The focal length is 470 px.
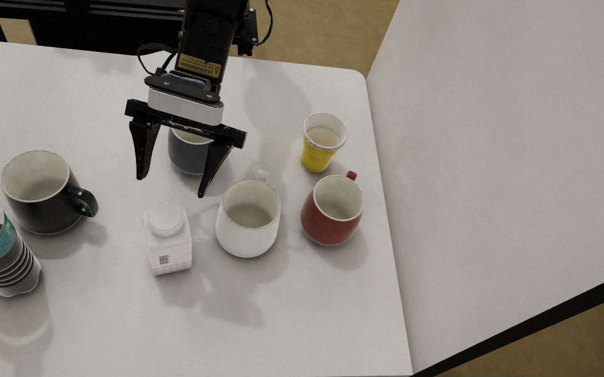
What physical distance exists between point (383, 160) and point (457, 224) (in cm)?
28.8

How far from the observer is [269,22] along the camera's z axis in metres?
2.129

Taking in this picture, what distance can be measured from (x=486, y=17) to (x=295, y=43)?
1623 mm

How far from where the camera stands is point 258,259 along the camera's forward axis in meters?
0.717

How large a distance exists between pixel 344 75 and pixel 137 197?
47.9cm

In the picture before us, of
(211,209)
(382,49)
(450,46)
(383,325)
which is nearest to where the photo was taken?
(450,46)

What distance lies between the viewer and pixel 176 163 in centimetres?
74.6

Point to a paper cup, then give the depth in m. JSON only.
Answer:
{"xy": [327, 133], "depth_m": 0.806}

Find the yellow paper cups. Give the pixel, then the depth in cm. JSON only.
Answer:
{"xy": [314, 154], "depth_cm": 76.9}

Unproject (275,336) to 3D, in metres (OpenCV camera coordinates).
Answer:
(-0.037, 0.207, 0.662)

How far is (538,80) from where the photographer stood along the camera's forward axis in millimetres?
454

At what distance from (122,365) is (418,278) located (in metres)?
0.418

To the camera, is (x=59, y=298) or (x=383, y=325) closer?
(x=59, y=298)

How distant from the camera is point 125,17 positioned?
1.026 metres

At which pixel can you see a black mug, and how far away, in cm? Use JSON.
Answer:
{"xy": [56, 199], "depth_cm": 62.1}

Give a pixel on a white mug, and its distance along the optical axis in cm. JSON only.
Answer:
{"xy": [259, 224], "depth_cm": 74.3}

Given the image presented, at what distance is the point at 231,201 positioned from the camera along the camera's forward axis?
0.723 meters

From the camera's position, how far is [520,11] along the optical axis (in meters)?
0.487

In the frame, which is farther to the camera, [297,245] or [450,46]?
[297,245]

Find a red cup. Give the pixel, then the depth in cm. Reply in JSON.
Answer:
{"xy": [333, 221], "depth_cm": 68.1}

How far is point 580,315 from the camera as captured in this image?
1.645 meters

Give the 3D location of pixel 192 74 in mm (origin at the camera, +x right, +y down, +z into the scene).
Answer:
(-123, -128, 532)
